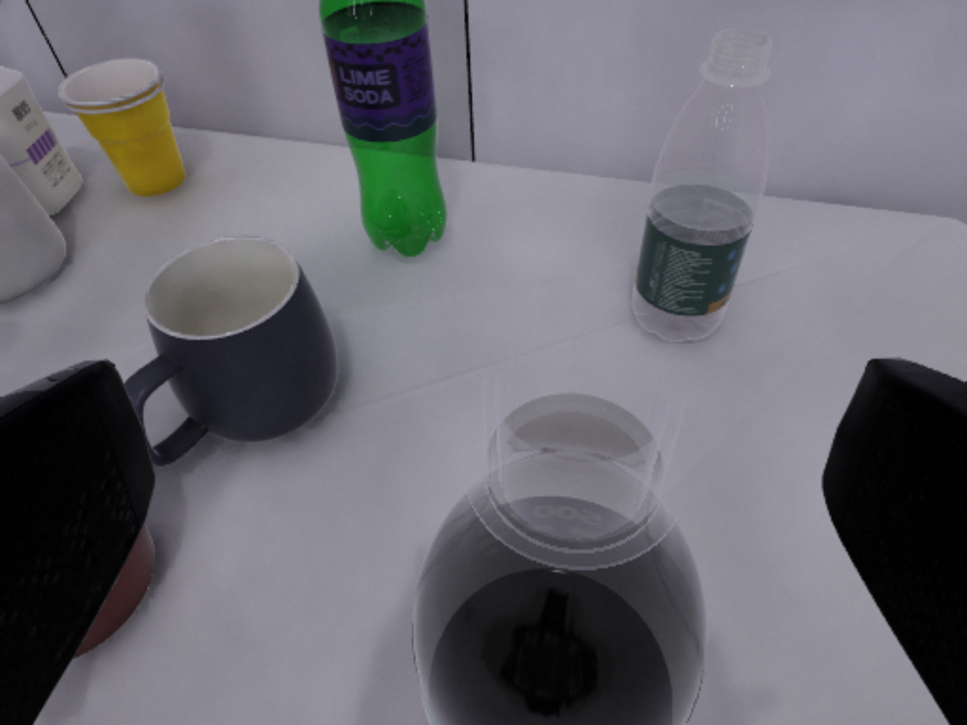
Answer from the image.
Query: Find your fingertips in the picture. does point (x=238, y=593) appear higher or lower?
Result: Point (x=238, y=593) is lower in the picture.
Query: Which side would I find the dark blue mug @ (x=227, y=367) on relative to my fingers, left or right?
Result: Left, I think.
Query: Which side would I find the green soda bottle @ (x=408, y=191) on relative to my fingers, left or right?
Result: Left, I think.
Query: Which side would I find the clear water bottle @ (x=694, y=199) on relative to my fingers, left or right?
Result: Right, I think.
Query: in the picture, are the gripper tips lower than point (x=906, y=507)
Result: No.
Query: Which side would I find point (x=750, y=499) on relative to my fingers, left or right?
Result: Right, I think.
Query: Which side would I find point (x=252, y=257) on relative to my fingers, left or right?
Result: Left, I think.
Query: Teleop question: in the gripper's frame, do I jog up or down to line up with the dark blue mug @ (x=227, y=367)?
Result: You'd move down.
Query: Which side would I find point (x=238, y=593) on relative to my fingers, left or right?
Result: Left, I think.
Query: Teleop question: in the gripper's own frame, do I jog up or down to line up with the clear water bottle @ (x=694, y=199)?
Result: It's down in the gripper's frame.
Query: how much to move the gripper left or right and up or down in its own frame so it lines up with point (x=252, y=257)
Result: The alignment correction needed for point (x=252, y=257) in gripper coordinates is 13.3 cm left and 8.6 cm down.
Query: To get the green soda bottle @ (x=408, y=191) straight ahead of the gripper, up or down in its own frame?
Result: Go down.
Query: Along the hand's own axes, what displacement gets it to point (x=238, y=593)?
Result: The gripper should go 11.9 cm left, 20.5 cm down and 14.8 cm forward.
